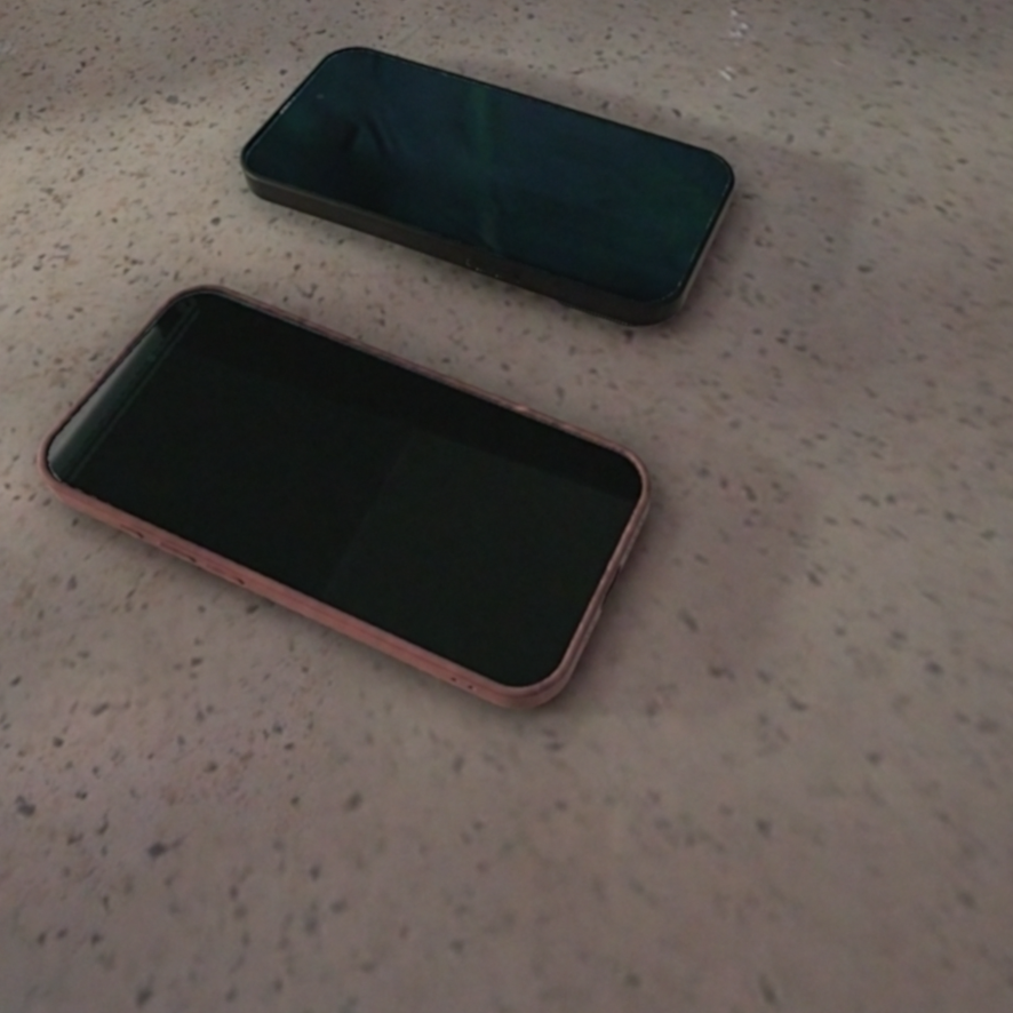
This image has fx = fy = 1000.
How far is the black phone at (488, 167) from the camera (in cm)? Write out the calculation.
Real size ≈ 14.5 cm
Edges: (289, 102), (701, 237)
Size in the image = √((701 − 289)² + (237 − 102)²) = 434 px
Distance from the camera = focal length × real size ÷ size in the image = 1000 × 14.5 ÷ 434 = 33.4 cm
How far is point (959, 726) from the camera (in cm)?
23.7
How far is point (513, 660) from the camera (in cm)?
23.2
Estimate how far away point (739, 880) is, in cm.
21.7
